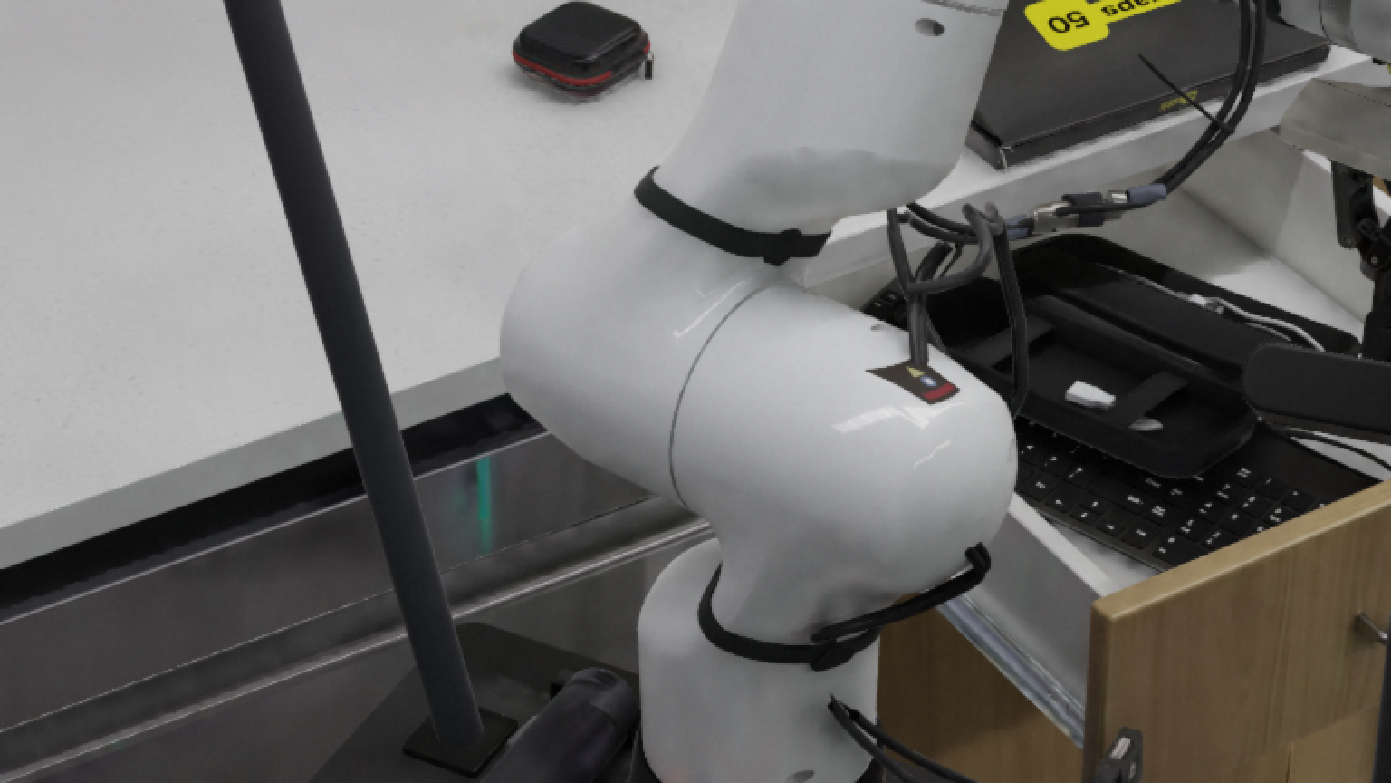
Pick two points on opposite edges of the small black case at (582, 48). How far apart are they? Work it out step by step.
Actual size ≈ 8.2 cm
Edges: (519, 68), (642, 30)
Size in pixels = √((642 - 519)² + (68 - 30)²) = 129 px
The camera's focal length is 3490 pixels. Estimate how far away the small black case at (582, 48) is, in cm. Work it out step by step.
Depth = focal length · actual size / size in pixels = 3490 · 8.2 / 129 = 221.8 cm
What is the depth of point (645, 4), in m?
2.318
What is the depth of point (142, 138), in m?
2.195
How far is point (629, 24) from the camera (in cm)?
223.0
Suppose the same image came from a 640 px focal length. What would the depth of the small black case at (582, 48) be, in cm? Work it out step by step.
Depth = focal length · actual size / size in pixels = 640 · 8.2 / 129 = 40.7 cm
